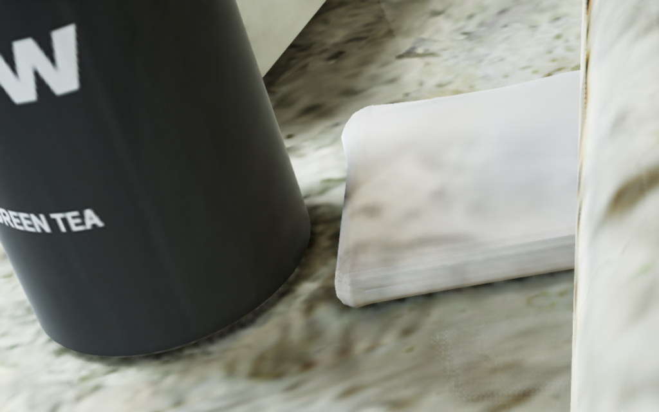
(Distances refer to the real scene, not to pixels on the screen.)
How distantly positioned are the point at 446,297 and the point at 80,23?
10.1 cm

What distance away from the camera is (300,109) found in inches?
16.95

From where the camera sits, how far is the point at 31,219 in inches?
13.19

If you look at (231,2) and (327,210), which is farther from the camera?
(327,210)

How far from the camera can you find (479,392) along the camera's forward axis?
0.314 m

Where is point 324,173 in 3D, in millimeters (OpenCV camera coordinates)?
(-1, -8, 399)

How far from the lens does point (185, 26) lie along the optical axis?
321mm

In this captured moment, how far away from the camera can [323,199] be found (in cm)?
38.9

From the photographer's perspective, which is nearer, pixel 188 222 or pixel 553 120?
pixel 188 222

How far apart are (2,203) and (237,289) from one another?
55 mm

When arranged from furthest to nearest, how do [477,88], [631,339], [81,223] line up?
1. [477,88]
2. [81,223]
3. [631,339]

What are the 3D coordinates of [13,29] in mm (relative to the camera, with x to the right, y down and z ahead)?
(-62, -35, 305)

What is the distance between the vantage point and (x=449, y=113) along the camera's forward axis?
1.257ft

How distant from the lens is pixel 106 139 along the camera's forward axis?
0.320 m

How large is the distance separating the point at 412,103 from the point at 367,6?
0.292ft

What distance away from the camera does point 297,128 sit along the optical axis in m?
0.422

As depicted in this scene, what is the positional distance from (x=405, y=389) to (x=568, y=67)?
0.411ft

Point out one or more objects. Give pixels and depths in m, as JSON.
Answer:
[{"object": "folded tissue", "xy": [396, 174], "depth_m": 0.367}]
